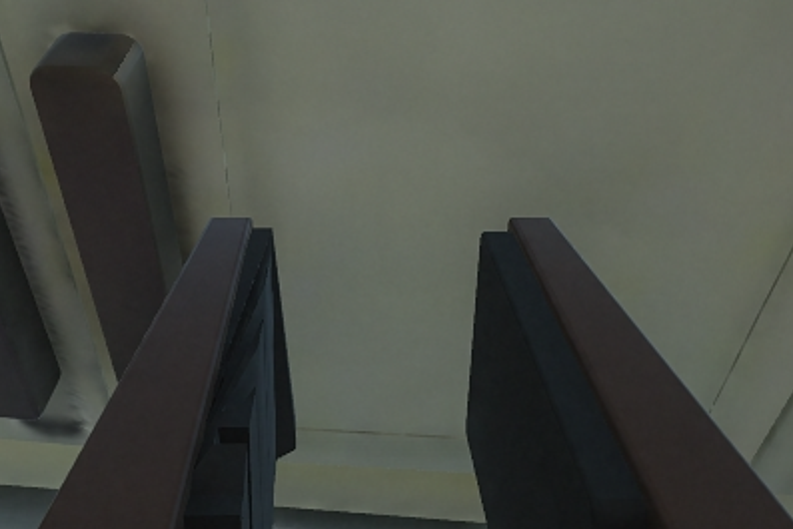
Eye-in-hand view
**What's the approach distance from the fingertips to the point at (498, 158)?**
The along-axis distance from the fingertips to the point at (498, 158) works out to 3.4 centimetres.

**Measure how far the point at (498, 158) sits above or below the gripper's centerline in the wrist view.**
In the tool frame, the up-or-down offset from the tool line to the point at (498, 158) is 0.7 centimetres up.

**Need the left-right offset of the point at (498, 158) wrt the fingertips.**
The left/right displacement of the point at (498, 158) relative to the tool tip is 1.9 centimetres right.

